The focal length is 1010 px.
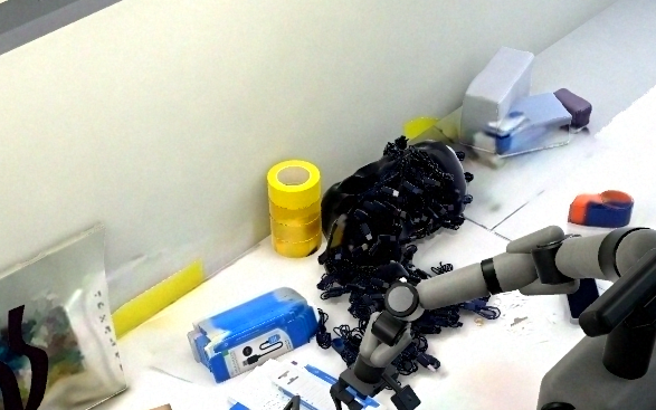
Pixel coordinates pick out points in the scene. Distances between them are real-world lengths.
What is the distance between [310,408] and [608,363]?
777 millimetres

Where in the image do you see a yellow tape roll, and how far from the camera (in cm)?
(295, 248), 231.9 cm

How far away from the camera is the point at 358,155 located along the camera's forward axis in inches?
100.33

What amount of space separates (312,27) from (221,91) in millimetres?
272

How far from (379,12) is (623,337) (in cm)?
127.7

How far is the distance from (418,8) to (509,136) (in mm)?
407

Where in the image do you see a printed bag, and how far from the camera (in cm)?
(3,380), 184.5 cm

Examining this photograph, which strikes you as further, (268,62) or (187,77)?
(268,62)

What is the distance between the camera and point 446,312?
2.111 m

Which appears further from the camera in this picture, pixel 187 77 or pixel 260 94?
pixel 260 94

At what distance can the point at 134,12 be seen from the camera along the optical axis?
1820 mm

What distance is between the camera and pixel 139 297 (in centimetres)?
215.3

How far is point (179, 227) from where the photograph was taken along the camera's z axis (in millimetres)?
2155

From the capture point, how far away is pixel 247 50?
2.083 meters

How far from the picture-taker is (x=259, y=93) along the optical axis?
2.167m

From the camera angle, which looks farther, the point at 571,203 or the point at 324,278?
the point at 571,203

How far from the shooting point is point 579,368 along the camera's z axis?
4.353 ft

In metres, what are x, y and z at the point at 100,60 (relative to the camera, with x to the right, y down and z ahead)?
(-0.409, -0.259, 1.807)

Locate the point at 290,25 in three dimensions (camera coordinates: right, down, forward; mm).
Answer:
(-81, -382, 2148)
